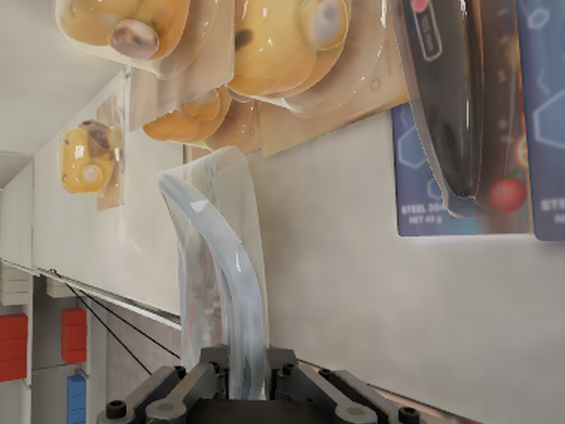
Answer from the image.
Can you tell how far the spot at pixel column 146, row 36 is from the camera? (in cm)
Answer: Around 20.1 centimeters
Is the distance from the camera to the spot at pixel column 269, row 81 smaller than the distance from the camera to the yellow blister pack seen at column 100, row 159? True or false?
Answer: True
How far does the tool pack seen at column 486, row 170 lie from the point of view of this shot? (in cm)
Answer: Around 17.2 centimeters
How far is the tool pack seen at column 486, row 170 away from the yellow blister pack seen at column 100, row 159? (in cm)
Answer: Around 47.7 centimeters
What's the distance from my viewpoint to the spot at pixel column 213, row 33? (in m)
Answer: Around 0.212 meters
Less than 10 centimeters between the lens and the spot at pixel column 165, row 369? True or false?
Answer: False
